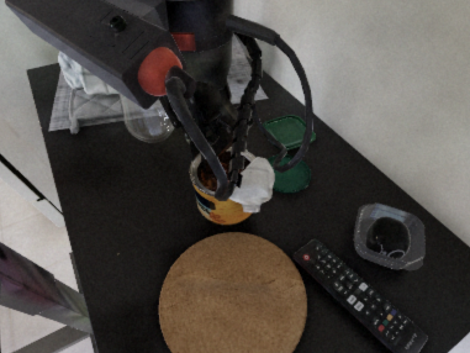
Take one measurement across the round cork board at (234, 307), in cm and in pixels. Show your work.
Actual span ≈ 18.0 cm
Opposite edges: (159, 307), (306, 307)
Span in pixels = 306 - 159 = 147 px
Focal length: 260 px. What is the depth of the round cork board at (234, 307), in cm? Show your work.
Depth = focal length * actual span / span in pixels = 260 * 18.0 / 147 = 31.8 cm
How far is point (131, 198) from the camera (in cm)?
40.9
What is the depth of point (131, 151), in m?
0.47
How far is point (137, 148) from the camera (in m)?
0.47
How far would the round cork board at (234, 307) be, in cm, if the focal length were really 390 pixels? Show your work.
Depth = focal length * actual span / span in pixels = 390 * 18.0 / 147 = 47.8 cm
